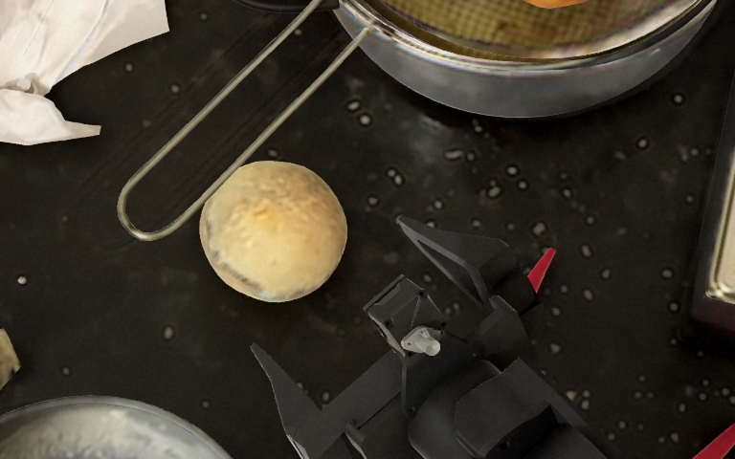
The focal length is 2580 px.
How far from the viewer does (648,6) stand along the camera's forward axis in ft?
4.410

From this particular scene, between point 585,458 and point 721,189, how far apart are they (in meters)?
0.183

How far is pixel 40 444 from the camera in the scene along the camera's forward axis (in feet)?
4.301

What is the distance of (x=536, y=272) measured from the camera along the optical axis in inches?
53.90

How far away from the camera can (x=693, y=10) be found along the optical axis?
1.304m

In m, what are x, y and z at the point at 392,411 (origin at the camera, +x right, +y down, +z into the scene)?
(0.012, 0.088, 1.247)

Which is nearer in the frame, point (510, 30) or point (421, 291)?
point (421, 291)

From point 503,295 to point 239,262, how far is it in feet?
0.475

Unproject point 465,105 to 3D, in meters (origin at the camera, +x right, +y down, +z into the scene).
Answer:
(0.053, -0.067, 1.396)

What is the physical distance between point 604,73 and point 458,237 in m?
0.124

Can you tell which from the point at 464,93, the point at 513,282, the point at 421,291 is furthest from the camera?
the point at 464,93

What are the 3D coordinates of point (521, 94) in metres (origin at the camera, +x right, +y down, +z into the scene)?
(0.081, -0.071, 1.360)

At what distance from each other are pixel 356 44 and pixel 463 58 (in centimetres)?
6.0

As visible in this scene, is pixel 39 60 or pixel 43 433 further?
pixel 39 60

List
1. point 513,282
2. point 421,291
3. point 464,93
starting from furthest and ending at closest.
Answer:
point 464,93 → point 513,282 → point 421,291

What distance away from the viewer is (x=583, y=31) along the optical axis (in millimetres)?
1348

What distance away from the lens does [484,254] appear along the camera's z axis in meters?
1.277

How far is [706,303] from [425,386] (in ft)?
0.500

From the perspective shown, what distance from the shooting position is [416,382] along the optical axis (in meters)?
1.237

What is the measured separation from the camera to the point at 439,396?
1250 millimetres

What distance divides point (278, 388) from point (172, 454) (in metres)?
0.071

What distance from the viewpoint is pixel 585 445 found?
3.983ft
